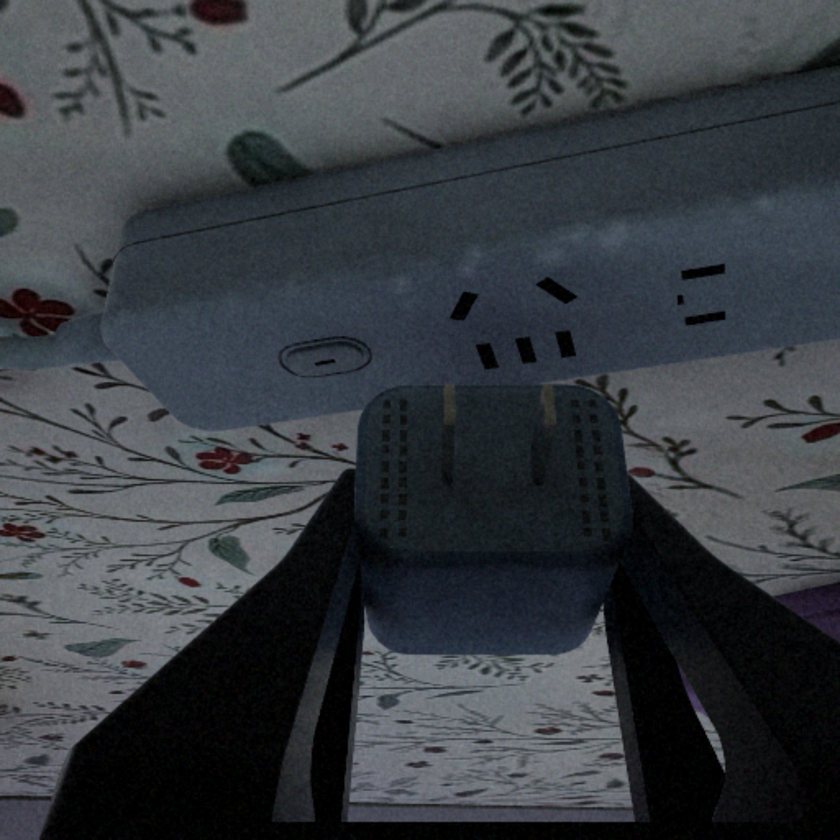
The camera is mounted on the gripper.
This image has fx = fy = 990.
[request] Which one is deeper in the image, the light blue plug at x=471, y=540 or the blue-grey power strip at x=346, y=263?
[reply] The blue-grey power strip.
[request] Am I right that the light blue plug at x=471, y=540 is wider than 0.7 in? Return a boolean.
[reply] true
